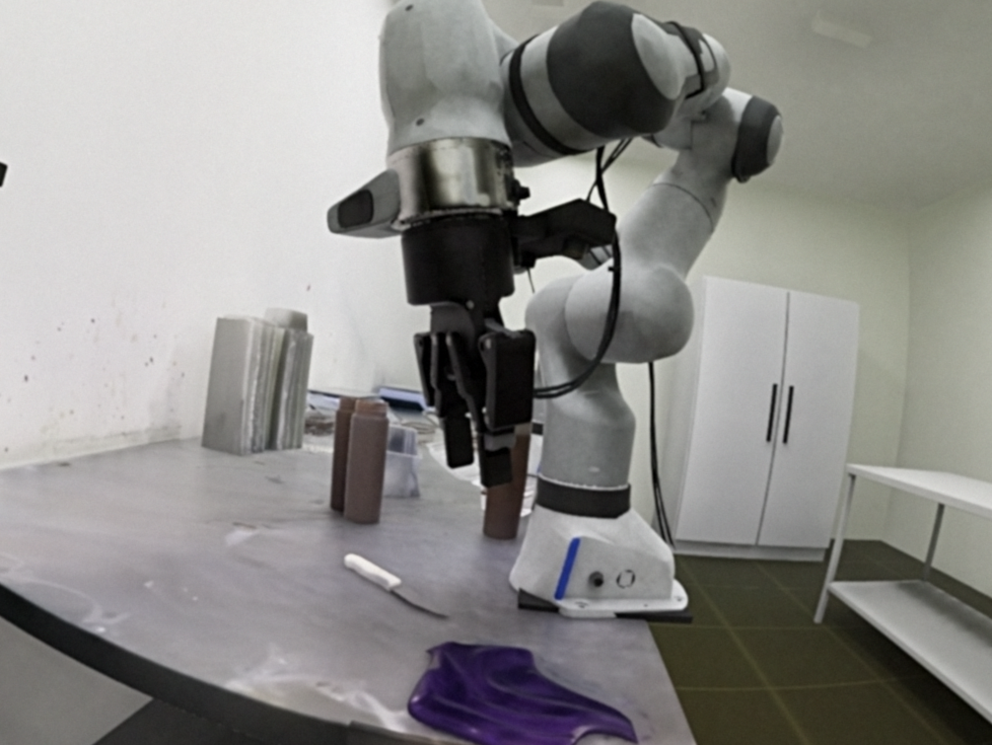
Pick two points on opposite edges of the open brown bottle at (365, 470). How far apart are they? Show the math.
True span ≈ 19.1 cm
Edge pixels: (361, 524), (372, 400)
Span in pixels = √((372 - 361)² + (524 - 400)²) = 124 px
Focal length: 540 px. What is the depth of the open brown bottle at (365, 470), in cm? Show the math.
Distance from the camera = focal length × true span / span in pixels = 540 × 19.1 / 124 = 83.2 cm
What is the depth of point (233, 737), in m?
0.998
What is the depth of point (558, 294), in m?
0.617
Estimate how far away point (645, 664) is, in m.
0.431
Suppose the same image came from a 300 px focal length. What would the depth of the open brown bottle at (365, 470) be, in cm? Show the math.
Distance from the camera = focal length × true span / span in pixels = 300 × 19.1 / 124 = 46.2 cm
